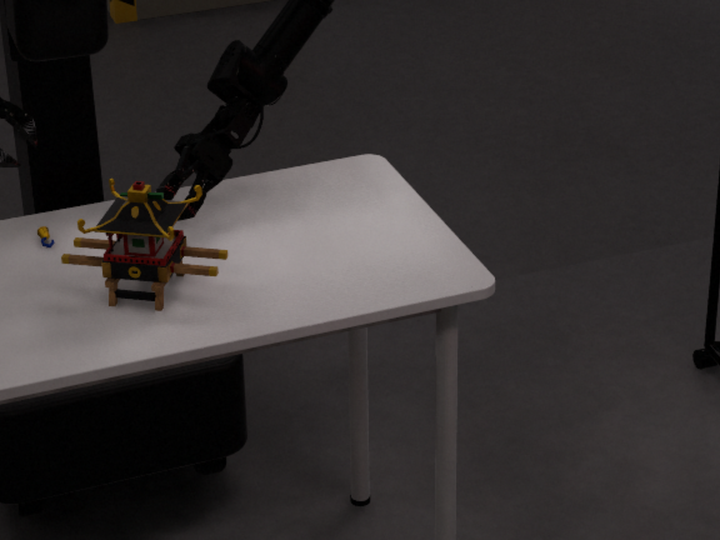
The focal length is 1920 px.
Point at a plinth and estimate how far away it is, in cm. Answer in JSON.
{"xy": [156, 273], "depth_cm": 328.2}
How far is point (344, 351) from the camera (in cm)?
469.6
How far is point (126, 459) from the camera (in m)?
4.033
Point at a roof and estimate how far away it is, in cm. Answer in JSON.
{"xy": [160, 218], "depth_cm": 327.3}
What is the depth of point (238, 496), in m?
4.176
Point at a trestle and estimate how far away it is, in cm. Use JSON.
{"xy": [158, 293], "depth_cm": 329.9}
